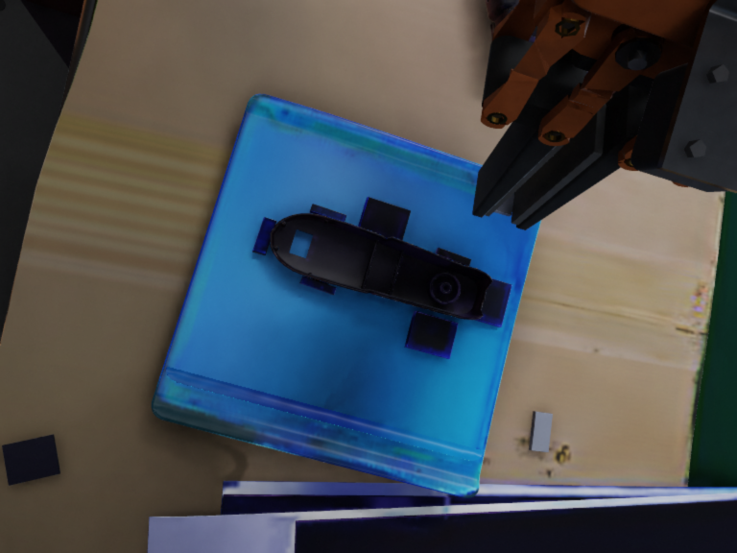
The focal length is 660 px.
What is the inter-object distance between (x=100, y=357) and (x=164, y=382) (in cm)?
3.3

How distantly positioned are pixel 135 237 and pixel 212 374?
0.240 feet

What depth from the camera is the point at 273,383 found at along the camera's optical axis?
295 mm

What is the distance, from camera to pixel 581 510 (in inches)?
13.47

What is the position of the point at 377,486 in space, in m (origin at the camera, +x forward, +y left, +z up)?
(0.321, -0.004, -0.102)

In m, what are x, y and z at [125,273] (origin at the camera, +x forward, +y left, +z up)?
(0.301, 0.111, 0.002)

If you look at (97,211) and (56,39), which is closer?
(97,211)

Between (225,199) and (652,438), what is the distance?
10.24 inches

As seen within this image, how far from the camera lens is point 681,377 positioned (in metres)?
0.370

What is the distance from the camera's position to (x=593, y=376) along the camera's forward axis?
356mm

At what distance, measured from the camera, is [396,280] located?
308mm

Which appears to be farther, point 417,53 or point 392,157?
point 417,53

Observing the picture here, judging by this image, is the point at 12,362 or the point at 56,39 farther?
the point at 56,39

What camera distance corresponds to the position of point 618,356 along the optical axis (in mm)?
361

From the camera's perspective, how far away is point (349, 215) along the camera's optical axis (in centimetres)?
31.0

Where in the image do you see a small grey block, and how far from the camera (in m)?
(537, 427), 0.342 m

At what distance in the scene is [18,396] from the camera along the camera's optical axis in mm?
286

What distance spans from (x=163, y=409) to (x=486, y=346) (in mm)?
150
